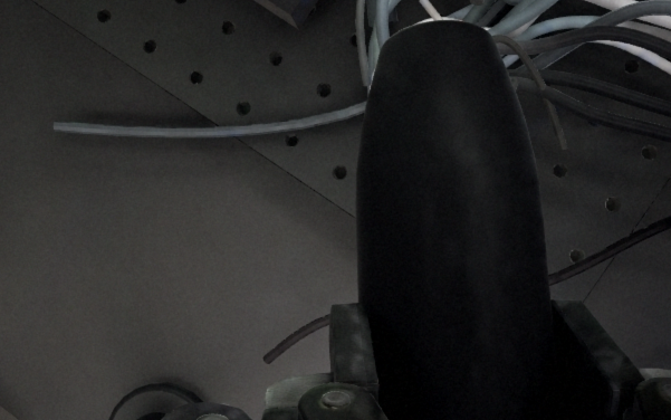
The estimated depth of the spot at 224,123 from the camera is 35.0 cm.
The depth of the spot at 127,249 is 37.1 cm.
Relative to the camera, the spot at 500,194 sits at a depth of 15.4 cm.
The camera is separated from the spot at 661,273 by 34.5 cm.
The estimated distance from the spot at 224,123 to the spot at 500,194 is 21.5 cm.
Relative to the camera, the spot at 274,161 sits at a depth of 34.8 cm.
Relative to the camera, the spot at 247,369 sits at a depth of 36.3 cm.
The z-distance from the camera to the spot at 613,136 is 33.2 cm.
